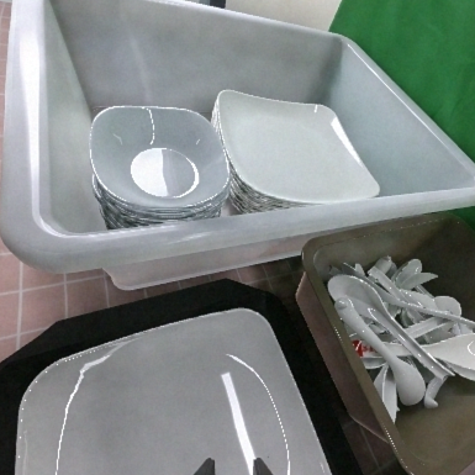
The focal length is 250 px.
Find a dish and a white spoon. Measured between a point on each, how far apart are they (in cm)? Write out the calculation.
Dish: pixel (157, 177), depth: about 25.3 cm
White spoon: pixel (360, 296), depth: about 27.6 cm
Offset in the image plane: about 25.5 cm
Depth offset = 27.6 - 25.3 = 2.3 cm
Distance = sqrt(offset in the image plane^2 + depth offset^2) = sqrt(25.5^2 + 2.3^2) = 25.6 cm
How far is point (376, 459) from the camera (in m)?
0.269
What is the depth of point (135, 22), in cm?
34.2
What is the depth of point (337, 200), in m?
0.359
